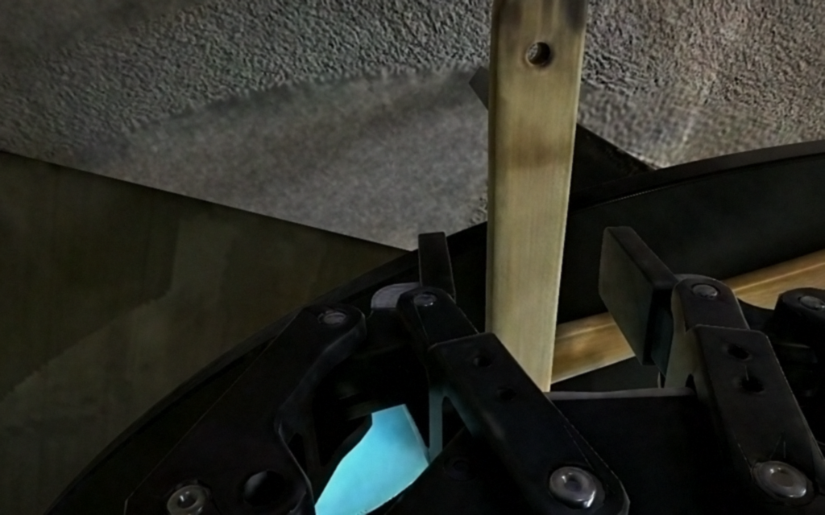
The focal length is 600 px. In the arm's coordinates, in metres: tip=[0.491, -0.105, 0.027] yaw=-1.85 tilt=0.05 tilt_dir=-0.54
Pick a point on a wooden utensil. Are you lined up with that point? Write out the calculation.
Wooden utensil: at (521, 227)
Where the gripper would land: (512, 236)
Offset right in the image ≈ 0.003 m
Offset up in the image ≈ 0.003 m
Image right, in the arm's axes = (cos(yaw), sin(yaw)) = (cos(-1.85), sin(-1.85)) = (-0.276, -0.961)
Image up, in the arm's axes = (-sin(yaw), cos(yaw)) = (0.961, -0.276)
Move = offset right × image right + offset up × image up = 0.003 × (-0.276, -0.961) + 0.003 × (0.961, -0.276) = (0.002, -0.004) m
Goal = tip + move = (0.491, -0.105) + (0.002, -0.004) = (0.493, -0.109) m
Distance to move = √(0.002² + (-0.004)²) = 0.004 m
Lined up (within 0.02 m)? 0.004 < 0.02, so yes
